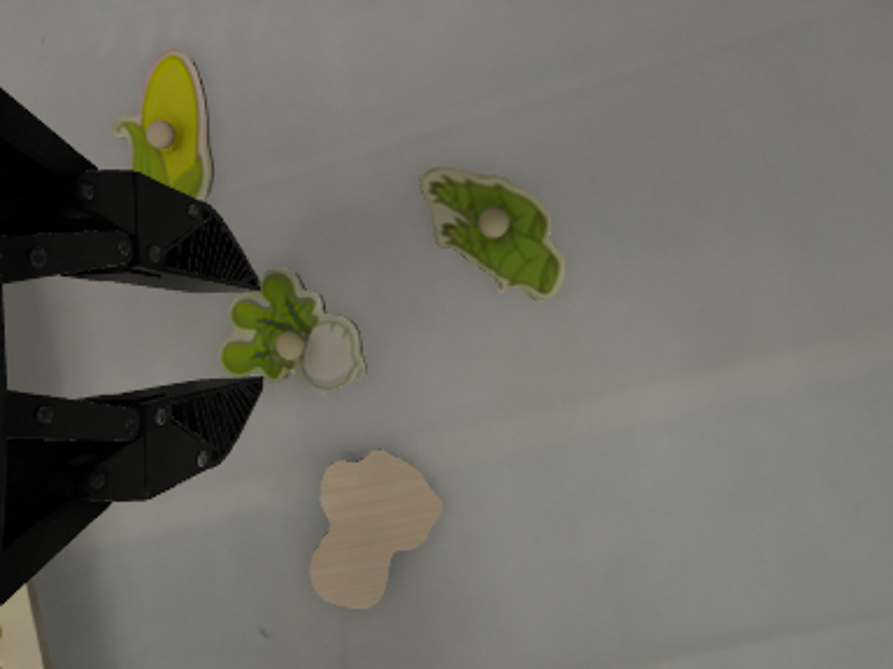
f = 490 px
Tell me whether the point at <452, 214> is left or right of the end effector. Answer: Right
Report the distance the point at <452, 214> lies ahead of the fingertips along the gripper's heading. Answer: 38 millimeters
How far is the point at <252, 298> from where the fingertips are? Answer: 46 millimeters
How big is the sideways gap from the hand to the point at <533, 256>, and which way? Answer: Right: 120 millimeters
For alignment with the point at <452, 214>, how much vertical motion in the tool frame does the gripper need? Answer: Up: 60 millimeters
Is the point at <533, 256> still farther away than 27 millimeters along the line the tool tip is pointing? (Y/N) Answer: Y
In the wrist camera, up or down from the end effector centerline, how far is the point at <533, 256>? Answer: Up: 40 millimeters
